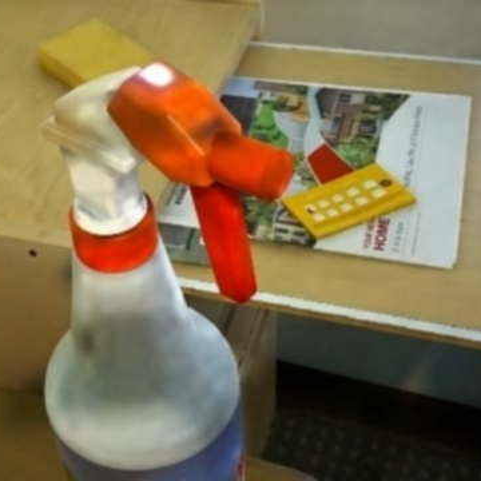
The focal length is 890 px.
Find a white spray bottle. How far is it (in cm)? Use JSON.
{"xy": [111, 370], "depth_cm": 35.0}
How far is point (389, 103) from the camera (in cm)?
77.9
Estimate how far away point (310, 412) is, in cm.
139.1
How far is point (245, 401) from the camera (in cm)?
104.6
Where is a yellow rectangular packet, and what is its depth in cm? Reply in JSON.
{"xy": [319, 213], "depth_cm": 67.5}
